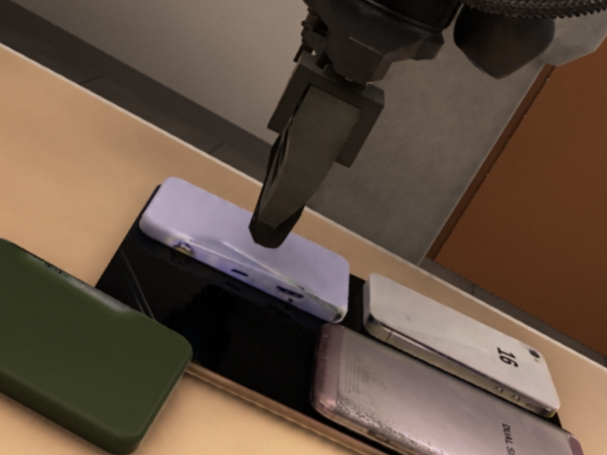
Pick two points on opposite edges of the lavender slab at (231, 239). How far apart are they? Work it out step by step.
True size ≈ 11.3 cm
Edges: (151, 201), (348, 294)
Apparent size = √((348 − 151)² + (294 − 201)²) = 218 px
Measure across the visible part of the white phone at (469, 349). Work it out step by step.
True size ≈ 11.5 cm
Edges: (363, 299), (556, 391)
Apparent size = √((556 − 363)² + (391 − 299)²) = 214 px
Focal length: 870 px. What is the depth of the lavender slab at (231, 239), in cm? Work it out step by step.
Distance = focal length × true size ÷ apparent size = 870 × 11.3 ÷ 218 = 45.1 cm
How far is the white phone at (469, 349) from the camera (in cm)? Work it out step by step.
Distance = focal length × true size ÷ apparent size = 870 × 11.5 ÷ 214 = 46.8 cm
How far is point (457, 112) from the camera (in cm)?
61.5
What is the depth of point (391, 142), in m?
0.635
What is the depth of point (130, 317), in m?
0.348
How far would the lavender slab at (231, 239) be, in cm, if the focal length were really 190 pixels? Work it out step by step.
Distance = focal length × true size ÷ apparent size = 190 × 11.3 ÷ 218 = 9.8 cm
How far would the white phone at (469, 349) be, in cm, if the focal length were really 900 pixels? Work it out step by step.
Distance = focal length × true size ÷ apparent size = 900 × 11.5 ÷ 214 = 48.4 cm
